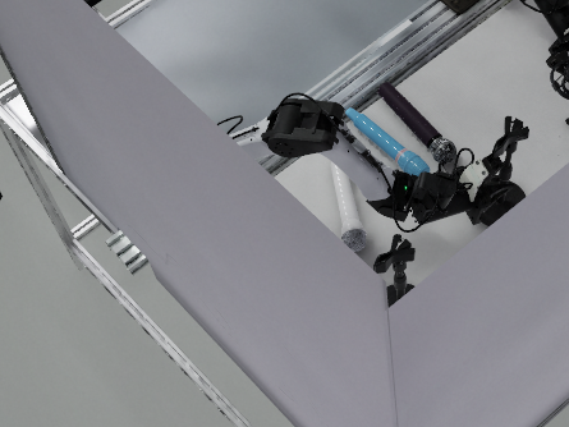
Depth check: which is nearer the camera, the spot at pixel x=79, y=232 or the spot at pixel x=472, y=133? The spot at pixel x=472, y=133 is closer.
Relative to the camera, is the spot at pixel x=379, y=10 farther off than the spot at pixel x=454, y=189? Yes or no? Yes.
Estimate the distance from the camera to the spot at pixel x=561, y=54. About 2.39 meters.
